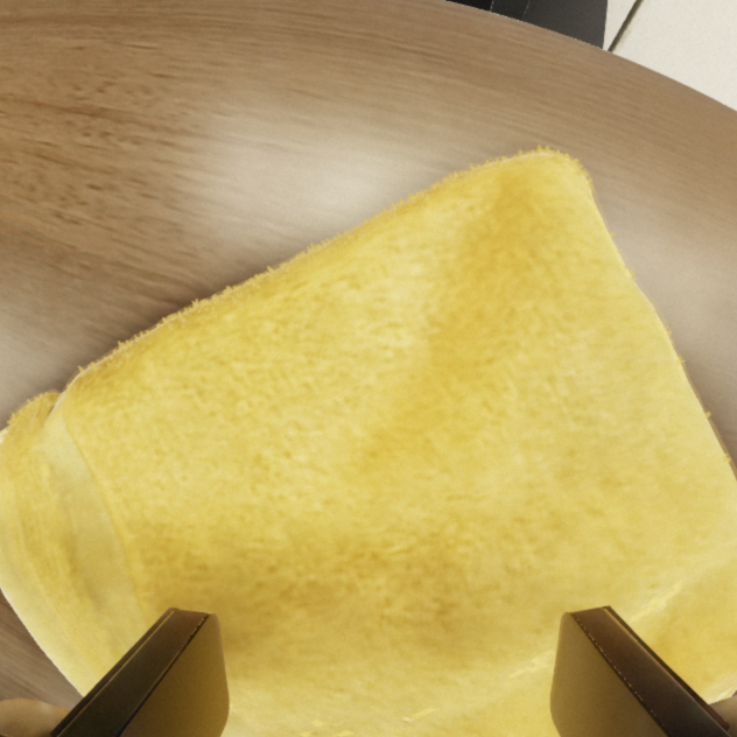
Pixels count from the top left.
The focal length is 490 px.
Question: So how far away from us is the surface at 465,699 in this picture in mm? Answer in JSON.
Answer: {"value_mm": 93}

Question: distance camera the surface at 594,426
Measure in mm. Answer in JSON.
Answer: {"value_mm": 89}

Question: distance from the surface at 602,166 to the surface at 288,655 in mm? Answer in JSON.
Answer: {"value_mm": 144}

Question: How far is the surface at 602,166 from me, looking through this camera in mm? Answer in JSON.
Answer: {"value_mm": 116}

